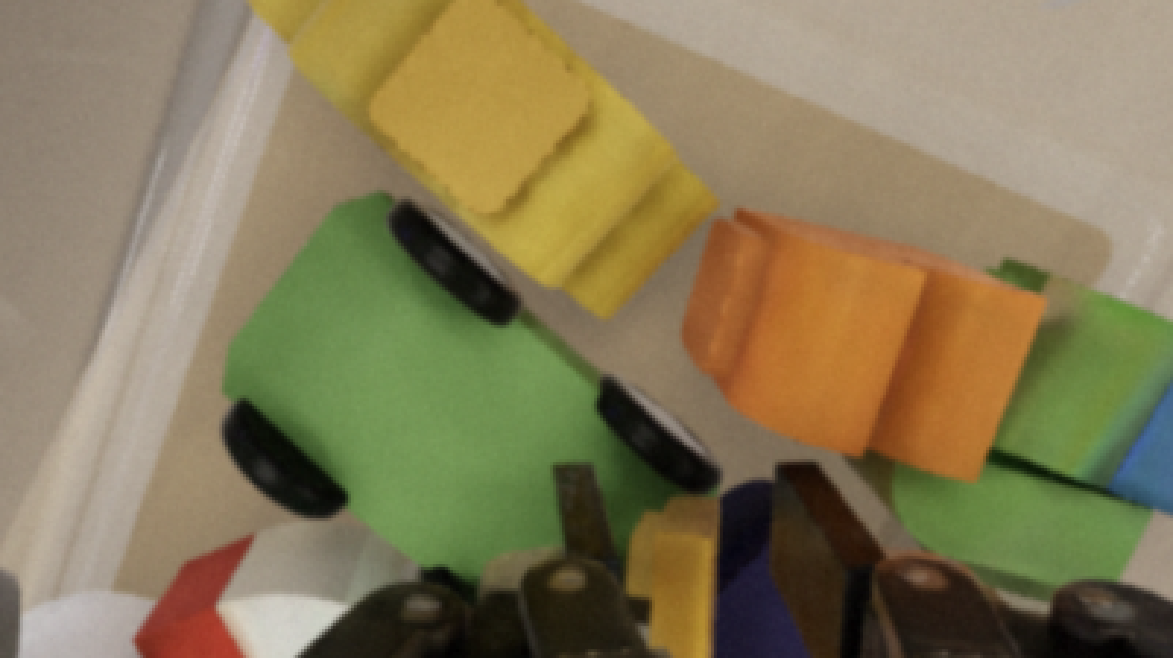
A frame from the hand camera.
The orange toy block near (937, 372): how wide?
From the image, the width of the orange toy block near (937, 372) is estimated at 58 millimeters.

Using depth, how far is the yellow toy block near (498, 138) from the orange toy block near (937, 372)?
The Euclidean distance from the yellow toy block near (498, 138) to the orange toy block near (937, 372) measures 80 millimeters.

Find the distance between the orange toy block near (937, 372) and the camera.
The orange toy block near (937, 372) is at a depth of 150 millimeters.

